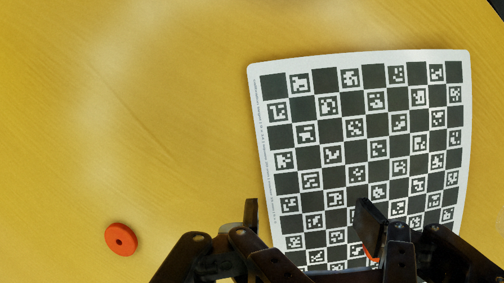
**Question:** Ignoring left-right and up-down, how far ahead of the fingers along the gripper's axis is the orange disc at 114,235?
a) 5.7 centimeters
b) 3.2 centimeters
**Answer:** a

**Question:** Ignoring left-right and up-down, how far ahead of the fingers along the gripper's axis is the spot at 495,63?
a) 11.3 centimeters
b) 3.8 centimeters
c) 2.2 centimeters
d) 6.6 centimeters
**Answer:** d

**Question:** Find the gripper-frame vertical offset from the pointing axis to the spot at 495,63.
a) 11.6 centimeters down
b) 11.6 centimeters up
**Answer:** b

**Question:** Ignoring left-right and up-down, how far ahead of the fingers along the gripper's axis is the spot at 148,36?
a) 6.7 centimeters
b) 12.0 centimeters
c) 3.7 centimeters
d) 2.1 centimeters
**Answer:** a

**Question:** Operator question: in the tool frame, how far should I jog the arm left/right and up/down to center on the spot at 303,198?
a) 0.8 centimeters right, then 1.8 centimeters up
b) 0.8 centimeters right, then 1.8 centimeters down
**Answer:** b

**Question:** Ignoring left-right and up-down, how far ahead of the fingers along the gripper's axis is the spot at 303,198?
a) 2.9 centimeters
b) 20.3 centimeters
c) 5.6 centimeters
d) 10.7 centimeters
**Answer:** c

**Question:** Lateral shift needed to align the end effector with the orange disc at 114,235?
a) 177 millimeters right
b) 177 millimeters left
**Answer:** b

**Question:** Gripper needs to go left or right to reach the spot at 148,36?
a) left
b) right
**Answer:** a

